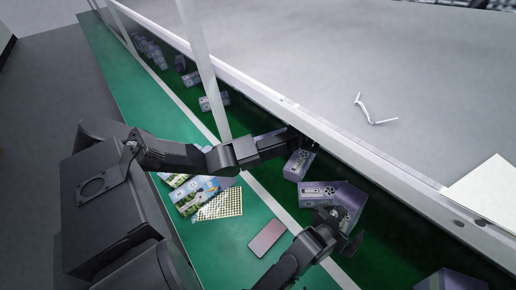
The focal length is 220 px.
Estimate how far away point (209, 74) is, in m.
0.729
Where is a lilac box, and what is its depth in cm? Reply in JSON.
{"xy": [156, 51], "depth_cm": 185.8}
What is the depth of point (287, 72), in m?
0.584
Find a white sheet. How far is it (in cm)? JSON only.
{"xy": [490, 178], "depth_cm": 29.3}
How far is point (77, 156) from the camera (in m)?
0.441
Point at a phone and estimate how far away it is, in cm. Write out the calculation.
Pixel: (266, 236)
Endpoints: (253, 253), (281, 222)
Apparent size = sqrt((281 - 253)^2 + (253 - 222)^2) = 42 px
Physical size: about 14.7 cm
Distance from the camera = focal length * physical size / apparent size = 220 * 14.7 / 42 = 77.0 cm
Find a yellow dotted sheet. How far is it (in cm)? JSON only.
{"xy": [220, 208], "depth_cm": 89.1}
